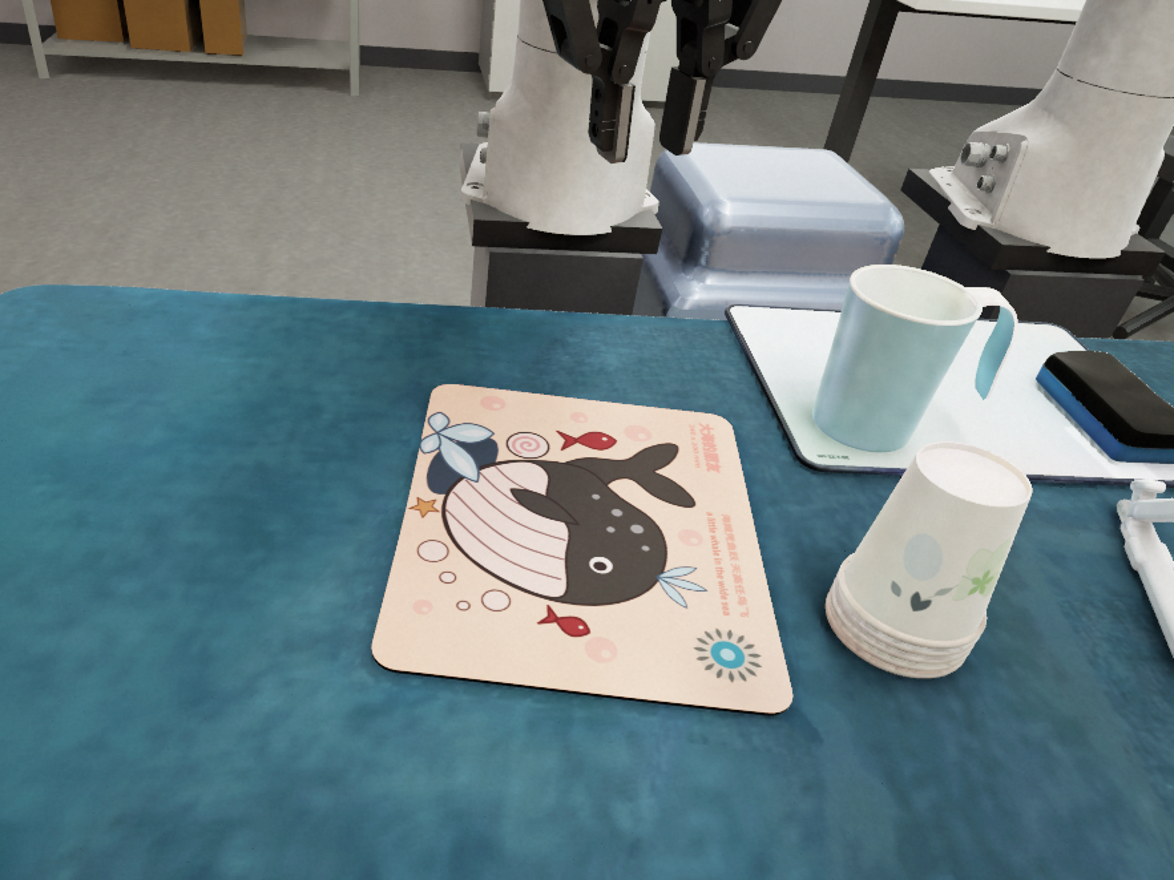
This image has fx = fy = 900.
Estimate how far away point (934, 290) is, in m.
0.576
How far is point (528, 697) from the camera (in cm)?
41.8
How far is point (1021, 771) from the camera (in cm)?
40.8
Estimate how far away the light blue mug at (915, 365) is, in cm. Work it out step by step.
True span ~ 11.4 cm
Edges: (891, 451), (941, 276)
Span in the image = sqrt((941 - 891)**2 + (451 - 276)**2) = 182 px
Depth = focal length * true span / span in the image = 900 * 11.4 / 182 = 56.4 cm
